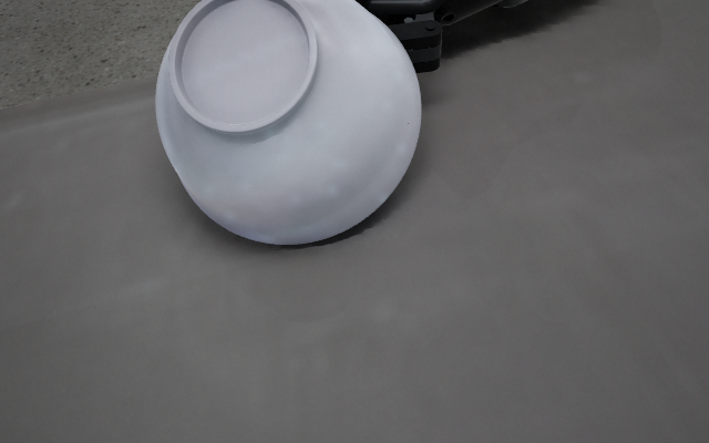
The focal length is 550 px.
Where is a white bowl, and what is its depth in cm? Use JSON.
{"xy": [289, 170], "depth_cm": 21.9}
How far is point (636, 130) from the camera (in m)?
0.303
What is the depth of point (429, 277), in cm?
25.4
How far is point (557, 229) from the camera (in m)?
0.266
